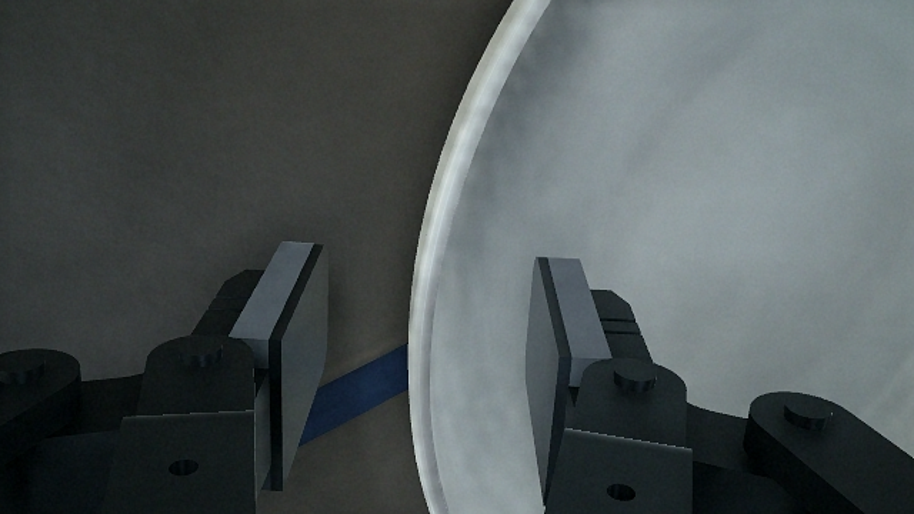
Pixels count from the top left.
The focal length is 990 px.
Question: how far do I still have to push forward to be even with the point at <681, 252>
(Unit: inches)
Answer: 2.1 in

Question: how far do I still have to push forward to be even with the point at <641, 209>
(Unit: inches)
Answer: 1.9 in

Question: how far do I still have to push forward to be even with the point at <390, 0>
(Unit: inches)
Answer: 1.1 in

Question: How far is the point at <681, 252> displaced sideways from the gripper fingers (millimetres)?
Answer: Right 51 mm

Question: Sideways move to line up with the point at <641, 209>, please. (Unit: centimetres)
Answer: Right 4.1 cm

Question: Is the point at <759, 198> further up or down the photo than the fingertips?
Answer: Up

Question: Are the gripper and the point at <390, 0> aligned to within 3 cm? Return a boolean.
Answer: False

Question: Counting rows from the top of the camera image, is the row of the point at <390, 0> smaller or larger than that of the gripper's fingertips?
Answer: Smaller

